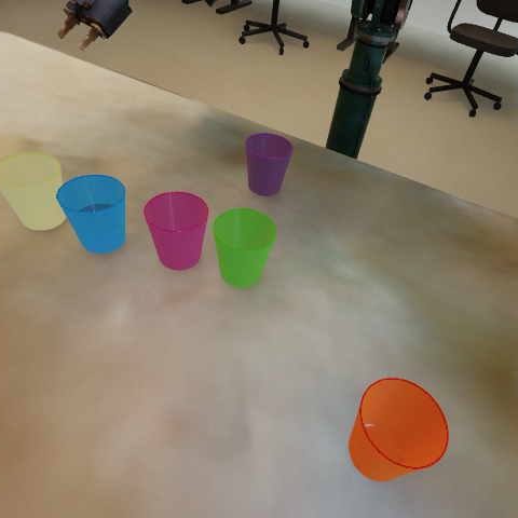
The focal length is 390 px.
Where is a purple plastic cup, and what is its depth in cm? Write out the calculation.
Location: (267, 148)
Edge pixels: (269, 133), (269, 196)
Apparent size = 196 - 133 = 63 px
Actual size ≈ 10.5 cm
Depth = focal length * actual size / apparent size = 390 * 10.5 / 63 = 65.0 cm
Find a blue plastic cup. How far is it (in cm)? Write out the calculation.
Location: (103, 204)
Edge pixels: (90, 174), (90, 252)
Apparent size = 252 - 174 = 78 px
Actual size ≈ 10.3 cm
Depth = focal length * actual size / apparent size = 390 * 10.3 / 78 = 51.5 cm
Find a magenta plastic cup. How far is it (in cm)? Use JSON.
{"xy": [171, 236], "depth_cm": 46.6}
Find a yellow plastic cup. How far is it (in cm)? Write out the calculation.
Location: (29, 192)
Edge pixels: (24, 153), (31, 228)
Apparent size = sqrt((31 - 24)^2 + (228 - 153)^2) = 75 px
Actual size ≈ 10.2 cm
Depth = focal length * actual size / apparent size = 390 * 10.2 / 75 = 53.0 cm
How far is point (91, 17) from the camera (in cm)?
95.3
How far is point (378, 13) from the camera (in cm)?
110.6
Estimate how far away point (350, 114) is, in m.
1.313
